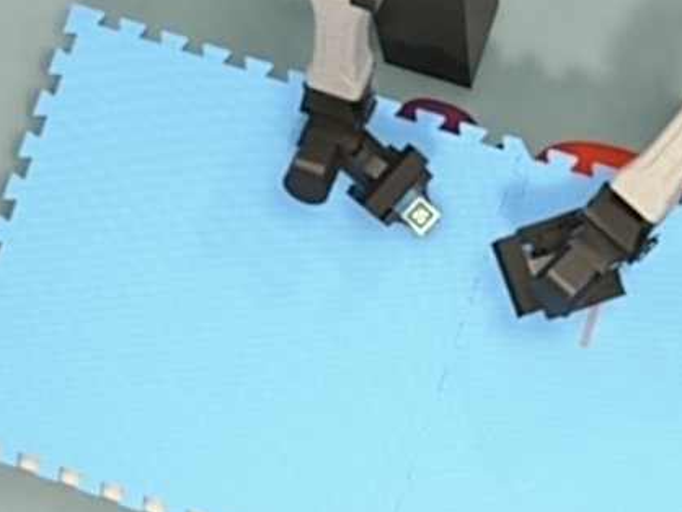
Calculate the distance from the point at (x=364, y=54) to the point at (x=661, y=436). (Unit: m) Tell me briefly.
Approximately 0.60 metres.
Could you estimate how far the point at (x=519, y=357) is from the camera? (Unit: m) Tell me briefly.
The camera is 2.25 metres from the point at (x=519, y=357).
Estimate the true distance between the point at (x=335, y=232) and the point at (x=627, y=173). (Unit: m) Tell me briefly.
0.50 metres
Out of the point at (x=100, y=35) and the point at (x=627, y=173), which is closer in? Tell me briefly.
the point at (x=627, y=173)
How far does the camera sit from the point at (x=661, y=436)? (Unit: m) Tell me briefly.
Maybe 2.22 metres.
Tell me if the point at (x=552, y=253) is beyond 0.9 metres from the camera. Answer yes or no.
Yes.
